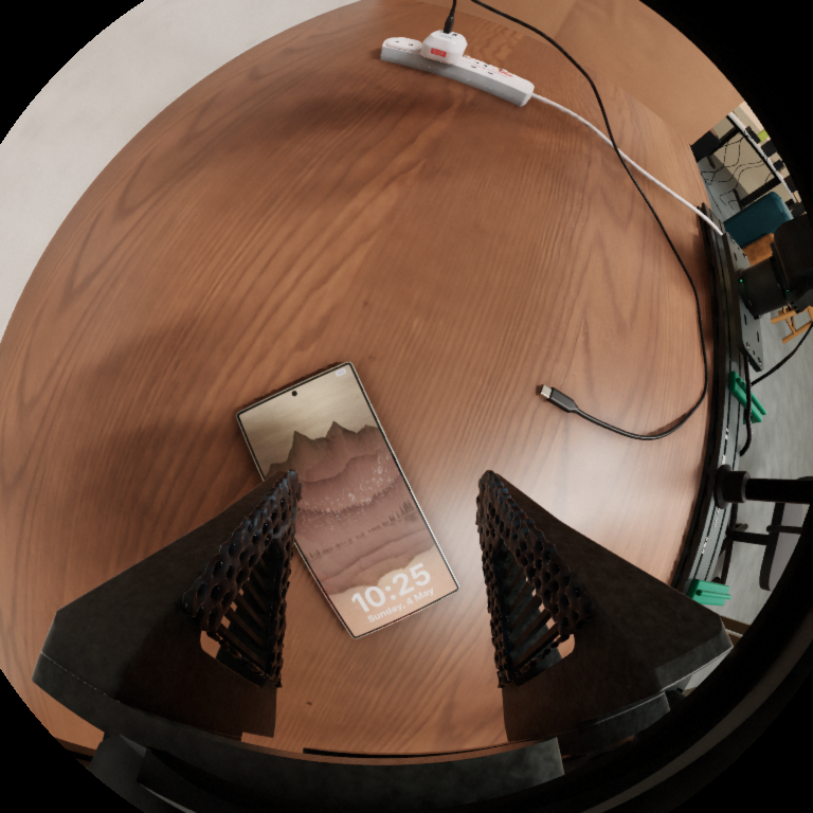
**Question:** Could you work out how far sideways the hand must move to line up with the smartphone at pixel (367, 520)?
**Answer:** It's 1.5cm left.

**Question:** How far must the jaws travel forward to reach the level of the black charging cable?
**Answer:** It's 11.2cm.

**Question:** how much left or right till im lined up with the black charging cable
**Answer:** Close to 15.0cm right.

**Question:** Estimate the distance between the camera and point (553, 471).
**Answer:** The depth is 22.1cm.

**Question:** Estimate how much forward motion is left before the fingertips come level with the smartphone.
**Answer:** Looks like 5.3cm.

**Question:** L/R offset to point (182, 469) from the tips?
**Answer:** It comes to 13.9cm left.

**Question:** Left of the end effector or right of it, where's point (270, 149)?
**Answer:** Left, I think.

